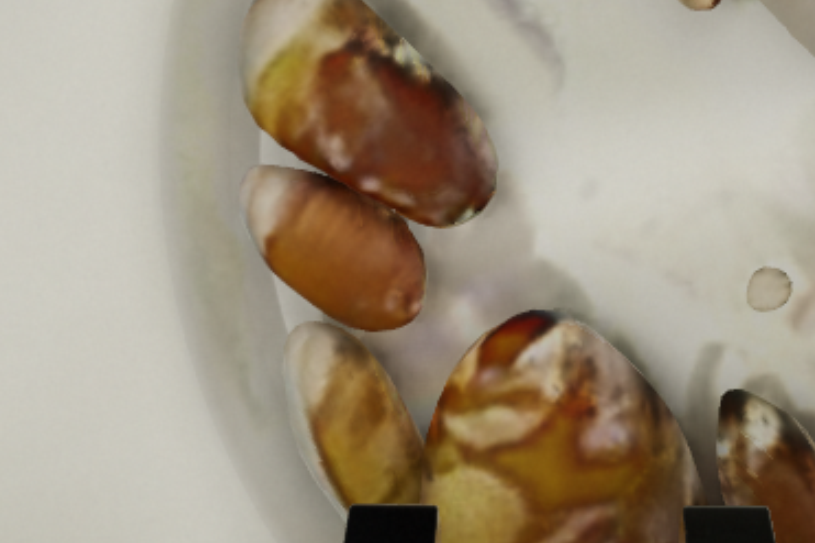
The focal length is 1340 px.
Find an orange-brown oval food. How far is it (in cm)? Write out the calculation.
Pixel: (319, 262)
Edge pixels: (239, 197), (425, 298)
Size in pixels = sqrt((425 - 239)^2 + (298 - 197)^2) = 212 px
True size: about 2.3 cm
Distance from the camera = focal length * true size / size in pixels = 1340 * 2.3 / 212 = 14.5 cm
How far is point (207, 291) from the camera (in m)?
0.143
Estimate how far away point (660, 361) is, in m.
0.149
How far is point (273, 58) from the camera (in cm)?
14.2
